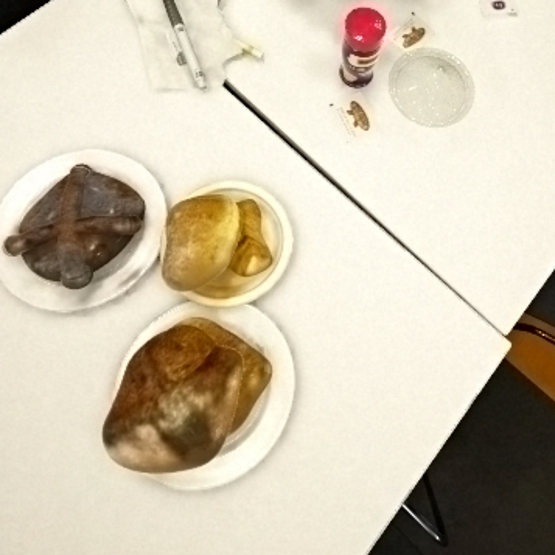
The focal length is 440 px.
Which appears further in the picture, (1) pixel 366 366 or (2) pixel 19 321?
(2) pixel 19 321

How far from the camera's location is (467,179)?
0.542m

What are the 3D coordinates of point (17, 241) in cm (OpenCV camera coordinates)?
(-26.2, -5.1, 54.2)

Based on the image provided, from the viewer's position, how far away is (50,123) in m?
0.592

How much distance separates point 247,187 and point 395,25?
0.322 meters

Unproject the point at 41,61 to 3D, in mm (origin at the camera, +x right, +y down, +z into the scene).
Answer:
(-300, -288, 597)

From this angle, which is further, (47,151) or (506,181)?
(47,151)

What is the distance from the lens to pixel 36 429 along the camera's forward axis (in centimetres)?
57.5

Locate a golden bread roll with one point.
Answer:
(184, 268)

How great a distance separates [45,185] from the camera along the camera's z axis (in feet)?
1.905

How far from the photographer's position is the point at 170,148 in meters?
0.578

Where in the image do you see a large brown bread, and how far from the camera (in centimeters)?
(167, 415), 46.4 centimeters

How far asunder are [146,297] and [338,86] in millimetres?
353

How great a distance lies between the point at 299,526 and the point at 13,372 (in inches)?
13.47

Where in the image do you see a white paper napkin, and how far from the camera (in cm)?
(196, 5), 56.0 cm

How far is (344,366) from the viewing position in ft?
1.801

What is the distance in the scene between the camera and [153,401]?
46.9cm

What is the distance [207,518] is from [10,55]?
1.961 ft

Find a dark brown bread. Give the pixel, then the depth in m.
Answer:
[70,223], 0.537 m

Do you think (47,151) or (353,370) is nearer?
(353,370)

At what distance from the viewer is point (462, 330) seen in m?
0.538
